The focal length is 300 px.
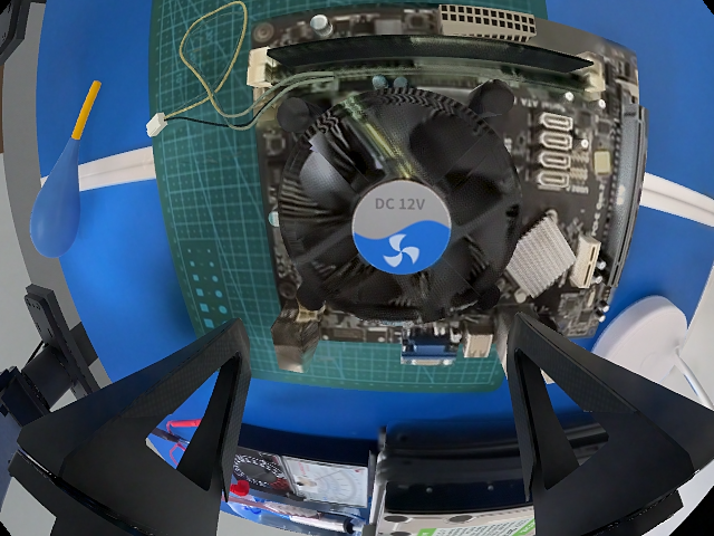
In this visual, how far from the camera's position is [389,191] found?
86 millimetres

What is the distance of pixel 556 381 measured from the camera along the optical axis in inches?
2.50

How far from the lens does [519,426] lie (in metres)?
0.08

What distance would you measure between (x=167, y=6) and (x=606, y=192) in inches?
10.33

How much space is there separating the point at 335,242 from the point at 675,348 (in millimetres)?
259

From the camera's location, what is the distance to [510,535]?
0.517ft

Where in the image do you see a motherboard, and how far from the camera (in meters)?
(386, 218), 0.090 meters

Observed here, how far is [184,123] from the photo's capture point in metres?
0.13

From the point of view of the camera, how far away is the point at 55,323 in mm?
223

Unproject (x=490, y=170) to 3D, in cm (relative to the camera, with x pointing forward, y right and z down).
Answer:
(9.4, 4.6, -3.4)

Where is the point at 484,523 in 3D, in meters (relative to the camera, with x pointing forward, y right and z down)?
(0.141, 0.088, 0.175)

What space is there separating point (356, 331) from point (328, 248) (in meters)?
0.06

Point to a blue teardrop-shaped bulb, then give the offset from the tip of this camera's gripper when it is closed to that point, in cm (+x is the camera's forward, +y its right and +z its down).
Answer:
(61, 210), offset (4.0, -21.7, -6.3)

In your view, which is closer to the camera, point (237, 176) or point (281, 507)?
point (237, 176)

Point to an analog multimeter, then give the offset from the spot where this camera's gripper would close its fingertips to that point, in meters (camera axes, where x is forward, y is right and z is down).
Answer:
[301, 474], offset (0.122, -0.055, 0.160)

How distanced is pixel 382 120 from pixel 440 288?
6.9cm

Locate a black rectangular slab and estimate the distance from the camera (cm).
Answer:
(414, 431), 19.4 cm

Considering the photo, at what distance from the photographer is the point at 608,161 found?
0.11 meters

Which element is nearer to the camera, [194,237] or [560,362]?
[560,362]

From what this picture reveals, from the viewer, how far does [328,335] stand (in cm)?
16.7

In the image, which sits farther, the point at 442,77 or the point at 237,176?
the point at 237,176
